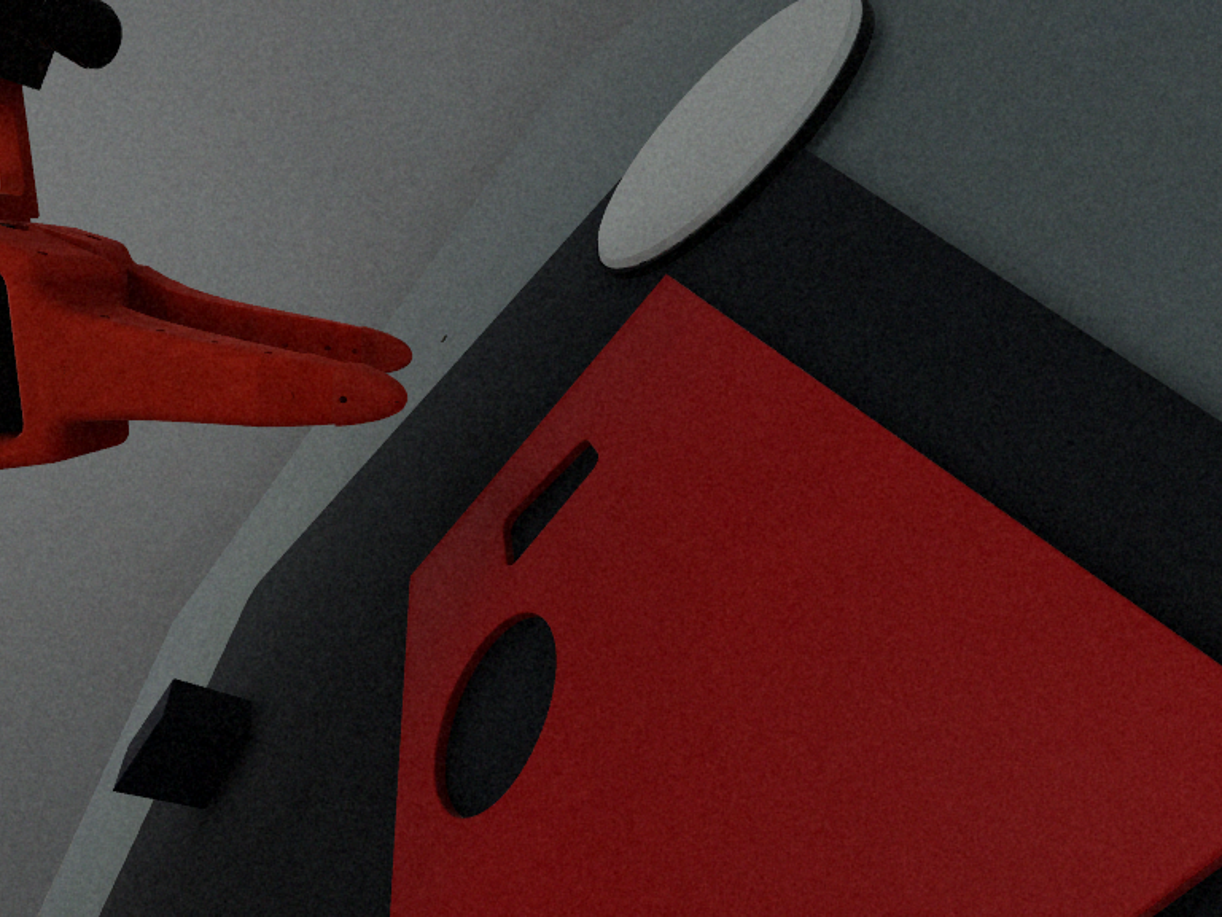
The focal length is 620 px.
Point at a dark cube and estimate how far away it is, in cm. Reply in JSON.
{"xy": [186, 723], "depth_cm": 22.0}
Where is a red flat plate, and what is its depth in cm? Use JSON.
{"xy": [953, 699], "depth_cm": 6.2}
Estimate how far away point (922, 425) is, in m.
0.086
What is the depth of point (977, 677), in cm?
6.1
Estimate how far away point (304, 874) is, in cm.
14.7
